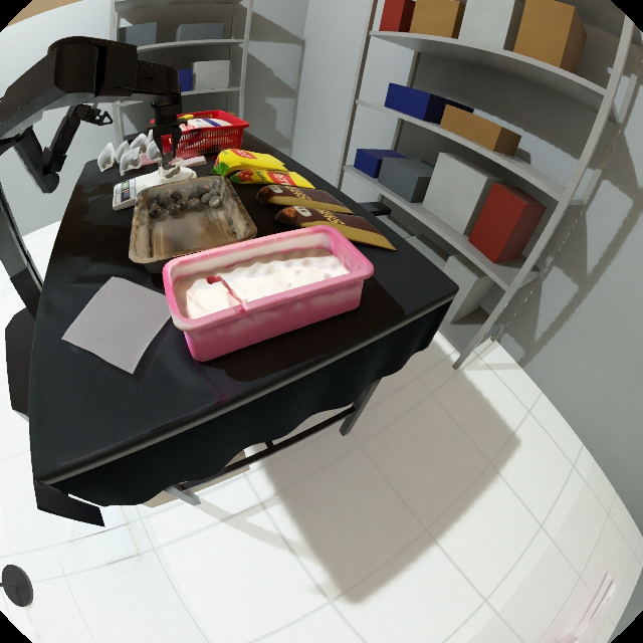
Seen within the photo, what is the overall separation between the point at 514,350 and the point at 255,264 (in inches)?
63.23

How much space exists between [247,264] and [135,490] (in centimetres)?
38.1

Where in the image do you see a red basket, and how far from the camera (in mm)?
(239,133), 837 mm

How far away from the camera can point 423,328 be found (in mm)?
550

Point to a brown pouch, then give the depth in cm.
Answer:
[376,238], 58.0 cm

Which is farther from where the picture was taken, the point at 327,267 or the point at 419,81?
the point at 419,81

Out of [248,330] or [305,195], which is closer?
[248,330]

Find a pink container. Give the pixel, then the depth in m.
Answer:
(311, 281), 0.419 m

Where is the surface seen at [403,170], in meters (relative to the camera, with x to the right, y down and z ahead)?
(0.405, -0.749, 1.308)

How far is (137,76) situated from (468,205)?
125.8 cm

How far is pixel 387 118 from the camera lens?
5.421 feet

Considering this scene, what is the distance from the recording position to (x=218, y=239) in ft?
1.72

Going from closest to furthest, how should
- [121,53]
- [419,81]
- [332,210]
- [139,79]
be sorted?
1. [121,53]
2. [139,79]
3. [332,210]
4. [419,81]

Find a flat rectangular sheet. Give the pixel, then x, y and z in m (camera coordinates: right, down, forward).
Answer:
(110, 327), at (-0.297, 0.008, 0.346)

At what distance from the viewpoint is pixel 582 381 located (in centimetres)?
109.9

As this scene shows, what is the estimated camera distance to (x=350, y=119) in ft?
4.54

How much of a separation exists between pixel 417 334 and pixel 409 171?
1080mm

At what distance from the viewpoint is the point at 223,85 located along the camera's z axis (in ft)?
5.65

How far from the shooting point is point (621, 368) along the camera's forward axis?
0.89 m

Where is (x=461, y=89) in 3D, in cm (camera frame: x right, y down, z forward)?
(75.5, -124.8, 113.8)

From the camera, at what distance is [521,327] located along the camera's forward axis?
1378 millimetres
